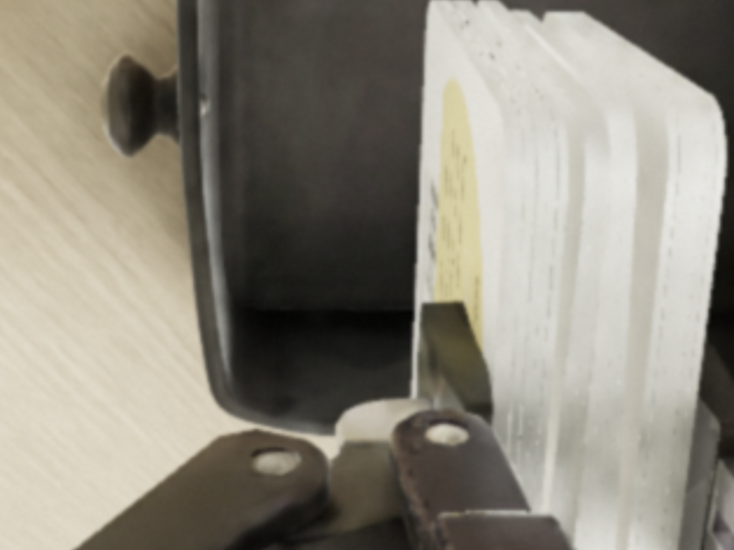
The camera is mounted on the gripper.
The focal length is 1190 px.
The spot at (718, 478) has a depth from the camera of 5.4 in.
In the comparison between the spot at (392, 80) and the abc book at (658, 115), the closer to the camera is the abc book at (658, 115).
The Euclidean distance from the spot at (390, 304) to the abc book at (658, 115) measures 7.2 in.
